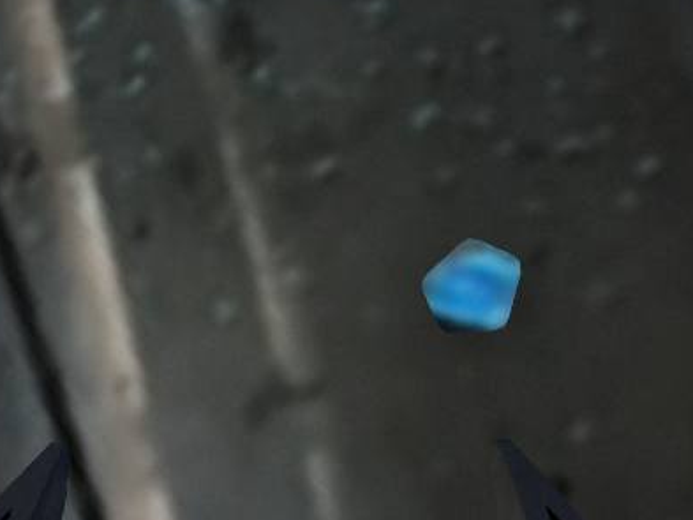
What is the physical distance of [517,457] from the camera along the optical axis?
104mm

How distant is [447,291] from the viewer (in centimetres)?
17.6

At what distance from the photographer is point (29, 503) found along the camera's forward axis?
3.81 inches

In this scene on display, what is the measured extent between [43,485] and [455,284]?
0.308 ft

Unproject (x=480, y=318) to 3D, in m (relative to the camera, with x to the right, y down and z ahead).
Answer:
(0.024, 0.010, 0.174)

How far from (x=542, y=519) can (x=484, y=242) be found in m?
0.086

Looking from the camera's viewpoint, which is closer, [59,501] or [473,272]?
[59,501]

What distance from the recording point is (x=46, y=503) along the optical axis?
0.325 ft

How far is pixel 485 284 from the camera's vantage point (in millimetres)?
175

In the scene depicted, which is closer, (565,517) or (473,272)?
(565,517)

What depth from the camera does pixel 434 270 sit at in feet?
0.583

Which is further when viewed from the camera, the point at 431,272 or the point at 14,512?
the point at 431,272

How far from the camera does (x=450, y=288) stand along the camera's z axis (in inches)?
6.93

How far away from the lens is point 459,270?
0.177 m

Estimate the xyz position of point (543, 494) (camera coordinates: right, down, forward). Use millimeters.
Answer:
(20, 24, 100)

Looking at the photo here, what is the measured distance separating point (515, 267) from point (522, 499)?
0.262 feet
